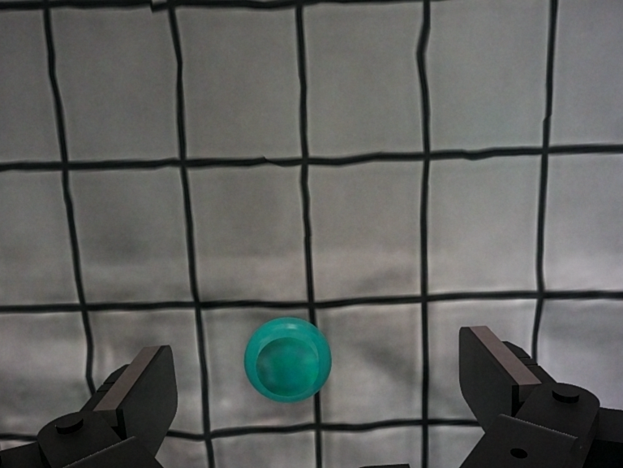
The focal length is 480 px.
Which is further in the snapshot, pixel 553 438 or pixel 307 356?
pixel 307 356

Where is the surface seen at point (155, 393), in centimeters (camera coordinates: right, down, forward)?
(-4.1, 4.2, 12.6)

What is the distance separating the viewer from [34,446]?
10.0 centimetres

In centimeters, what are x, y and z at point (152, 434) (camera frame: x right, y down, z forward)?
(-4.0, 5.1, 12.1)

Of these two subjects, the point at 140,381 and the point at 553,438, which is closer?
the point at 553,438

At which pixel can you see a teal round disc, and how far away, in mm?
(278, 352), 153 mm

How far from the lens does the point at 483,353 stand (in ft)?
0.399

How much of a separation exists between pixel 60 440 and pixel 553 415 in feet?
0.311

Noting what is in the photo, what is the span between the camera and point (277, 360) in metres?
0.153

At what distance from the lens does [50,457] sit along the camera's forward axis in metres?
0.088

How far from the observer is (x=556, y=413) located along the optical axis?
0.299ft

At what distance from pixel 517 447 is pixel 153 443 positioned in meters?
0.089

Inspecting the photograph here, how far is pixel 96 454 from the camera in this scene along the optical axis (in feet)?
0.262

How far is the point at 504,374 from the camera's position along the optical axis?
10.9 centimetres

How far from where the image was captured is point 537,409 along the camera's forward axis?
0.093 metres

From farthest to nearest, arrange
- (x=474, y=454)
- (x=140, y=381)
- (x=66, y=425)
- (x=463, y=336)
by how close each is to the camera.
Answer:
(x=463, y=336), (x=140, y=381), (x=66, y=425), (x=474, y=454)
